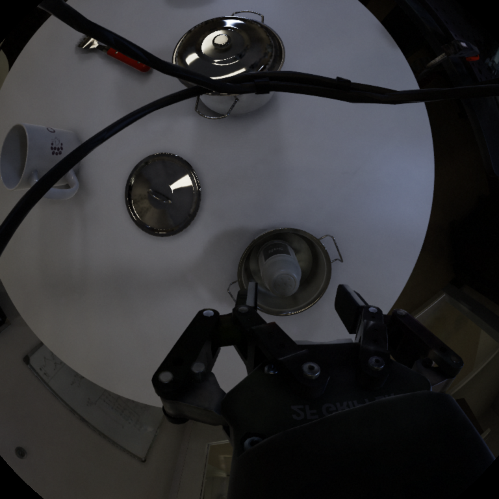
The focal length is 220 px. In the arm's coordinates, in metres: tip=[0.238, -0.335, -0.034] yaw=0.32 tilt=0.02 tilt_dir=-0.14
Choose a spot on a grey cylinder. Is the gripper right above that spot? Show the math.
Grey cylinder: pixel (277, 279)
Going straight down, the gripper lands at: (291, 279)
Error right in the image ≈ -0.013 m
Error up in the image ≈ 0.000 m
Image right, in the arm's axes = (cos(yaw), sin(yaw)) = (cos(0.32), sin(0.32)) = (0.949, 0.315)
Image up, in the arm's axes = (-sin(yaw), cos(yaw)) = (-0.315, 0.949)
Move = error right * image right + error up * image up = -0.013 * (0.949, 0.315) + 0.000 * (-0.315, 0.949) = (-0.012, -0.004) m
New position = tip + move = (0.238, -0.335) + (-0.012, -0.004) = (0.226, -0.339) m
Length of the move = sqrt((-0.012)^2 + (-0.004)^2) = 0.013 m
Lined up (within 0.02 m)? 0.013 < 0.02, so yes
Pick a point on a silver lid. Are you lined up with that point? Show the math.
Silver lid: pixel (159, 195)
Going straight down, the gripper lands at: (291, 279)
Error right in the image ≈ -0.145 m
Error up in the image ≈ 0.065 m
Image right, in the arm's axes = (cos(yaw), sin(yaw)) = (cos(0.32), sin(0.32)) = (0.949, 0.315)
Image up, in the arm's axes = (-sin(yaw), cos(yaw)) = (-0.315, 0.949)
Move = error right * image right + error up * image up = -0.145 * (0.949, 0.315) + 0.065 * (-0.315, 0.949) = (-0.158, 0.016) m
New position = tip + move = (0.238, -0.335) + (-0.158, 0.016) = (0.080, -0.319) m
Length of the move = sqrt((-0.158)^2 + 0.016^2) = 0.159 m
Lined up (within 0.02 m)? 0.159 >= 0.02, so no
